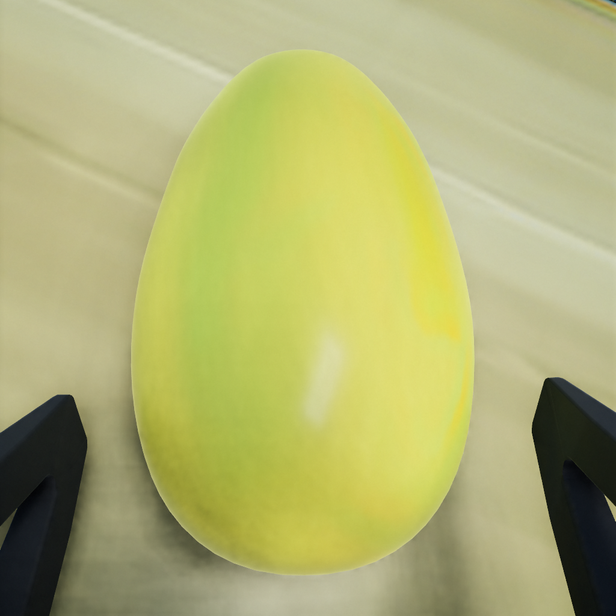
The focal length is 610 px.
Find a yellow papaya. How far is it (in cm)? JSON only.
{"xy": [360, 300], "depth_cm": 9.4}
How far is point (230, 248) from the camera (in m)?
0.099
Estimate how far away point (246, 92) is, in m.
0.123
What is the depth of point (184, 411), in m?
0.095
